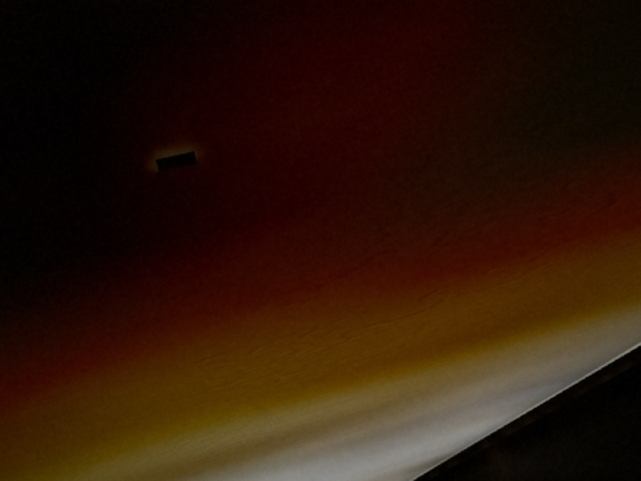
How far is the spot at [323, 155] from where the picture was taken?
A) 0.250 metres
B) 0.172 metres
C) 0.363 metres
B)
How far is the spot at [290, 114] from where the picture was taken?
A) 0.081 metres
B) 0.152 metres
B)
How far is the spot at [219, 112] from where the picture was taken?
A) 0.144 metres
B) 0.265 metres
A)
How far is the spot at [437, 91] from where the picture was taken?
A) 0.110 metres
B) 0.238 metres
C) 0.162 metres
C)
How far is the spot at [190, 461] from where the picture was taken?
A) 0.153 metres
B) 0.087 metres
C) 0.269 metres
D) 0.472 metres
D)
